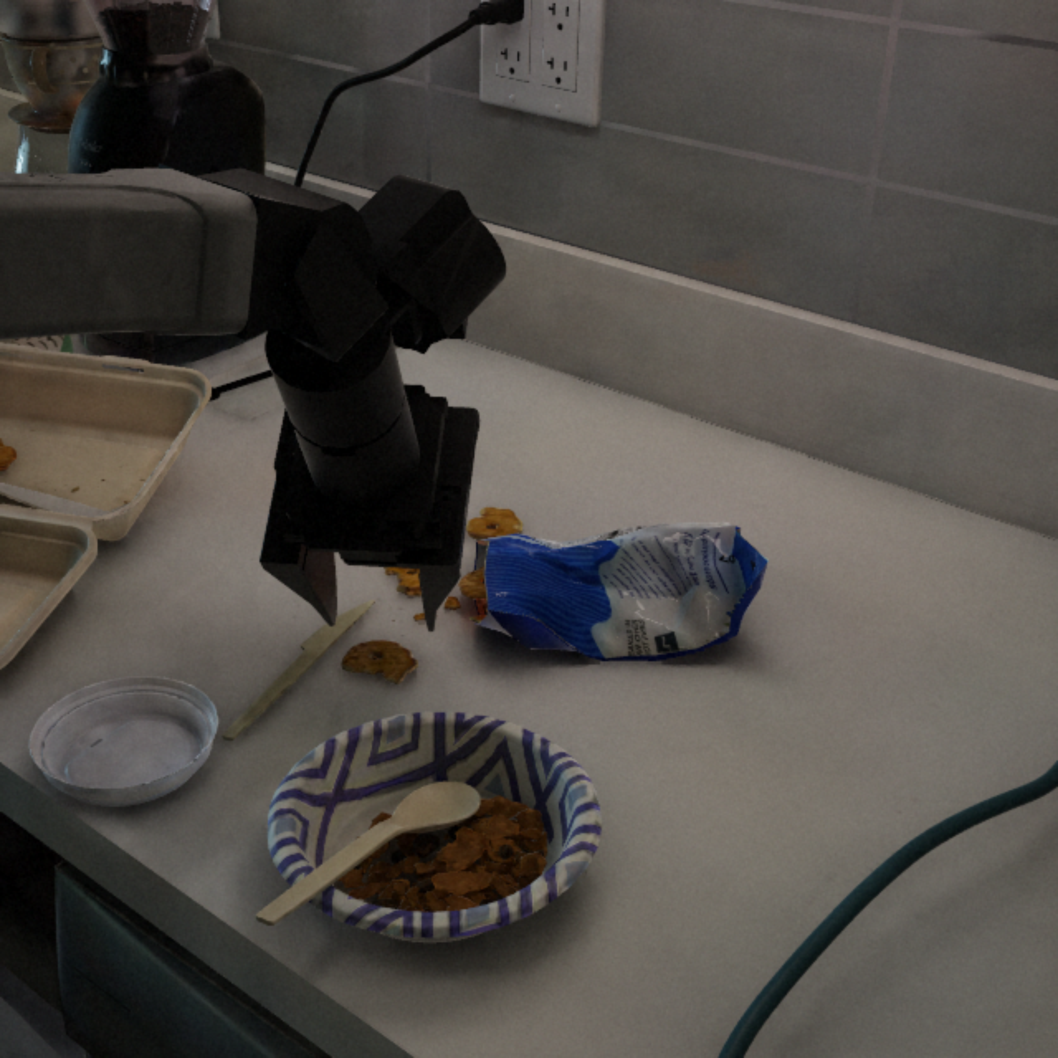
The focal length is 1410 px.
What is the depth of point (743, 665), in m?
0.818
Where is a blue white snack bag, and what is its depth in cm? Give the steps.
Pixel: (695, 584)
Edge pixels: (476, 605), (761, 585)
Size in the image = √((761 − 476)² + (605 − 585)²) = 286 px
Physical size ≈ 17.2 cm
Distance = focal length × physical size / size in the image = 1410 × 17.2 / 286 = 84.8 cm
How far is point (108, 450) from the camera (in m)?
0.982
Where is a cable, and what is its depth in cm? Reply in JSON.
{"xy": [799, 961], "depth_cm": 56.7}
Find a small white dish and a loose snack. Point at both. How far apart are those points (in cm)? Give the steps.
Small white dish: at (124, 744), depth ≈ 73.8 cm
Loose snack: at (392, 670), depth ≈ 79.8 cm
Difference across the image ≈ 13.8 cm
Depth difference = 79.8 − 73.8 = 6.0 cm
Straight-line distance = √(difference across the image² + depth difference²) = √(13.8² + 6.0²) = 15.0 cm
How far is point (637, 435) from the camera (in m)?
1.077
